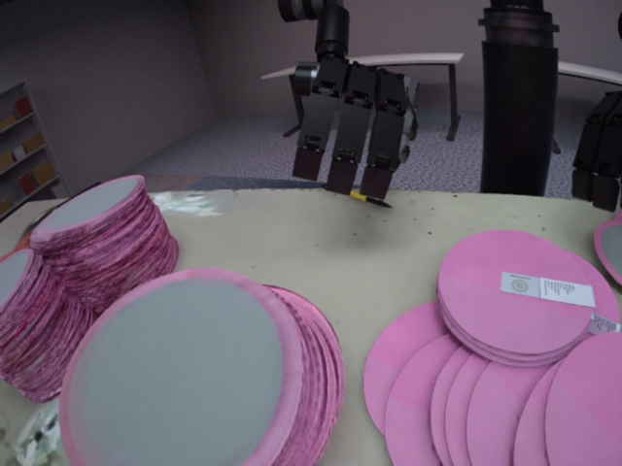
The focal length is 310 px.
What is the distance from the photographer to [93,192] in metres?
0.387

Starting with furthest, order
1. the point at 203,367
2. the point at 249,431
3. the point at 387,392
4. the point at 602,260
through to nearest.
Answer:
the point at 602,260 > the point at 387,392 > the point at 203,367 > the point at 249,431

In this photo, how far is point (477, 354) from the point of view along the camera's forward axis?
0.701 ft

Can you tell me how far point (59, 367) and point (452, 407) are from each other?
0.405 m

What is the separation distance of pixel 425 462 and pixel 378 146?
0.275 meters

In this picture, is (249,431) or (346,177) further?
(346,177)

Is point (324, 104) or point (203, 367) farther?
point (324, 104)

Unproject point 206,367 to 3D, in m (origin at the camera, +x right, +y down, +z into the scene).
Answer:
(-0.055, 0.071, 0.148)

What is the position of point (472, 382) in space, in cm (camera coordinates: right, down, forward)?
(12.3, 11.4, 19.6)

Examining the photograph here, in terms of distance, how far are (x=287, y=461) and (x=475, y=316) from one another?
0.193 m

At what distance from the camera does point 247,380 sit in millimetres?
140

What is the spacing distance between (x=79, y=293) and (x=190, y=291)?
25.2cm

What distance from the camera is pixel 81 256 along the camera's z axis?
0.949 feet

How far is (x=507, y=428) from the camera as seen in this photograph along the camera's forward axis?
0.155 meters

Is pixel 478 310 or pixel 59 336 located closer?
pixel 478 310

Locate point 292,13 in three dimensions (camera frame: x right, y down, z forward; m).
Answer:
(-0.049, -0.565, 0.662)

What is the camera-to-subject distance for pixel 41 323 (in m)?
0.239

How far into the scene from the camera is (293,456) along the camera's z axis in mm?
119

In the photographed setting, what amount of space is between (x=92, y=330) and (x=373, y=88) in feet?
1.098

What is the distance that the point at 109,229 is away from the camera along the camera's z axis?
31.1cm

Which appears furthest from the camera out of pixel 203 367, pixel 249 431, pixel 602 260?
pixel 602 260

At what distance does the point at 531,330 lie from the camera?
203 millimetres

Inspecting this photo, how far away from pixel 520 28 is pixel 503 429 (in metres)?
0.610
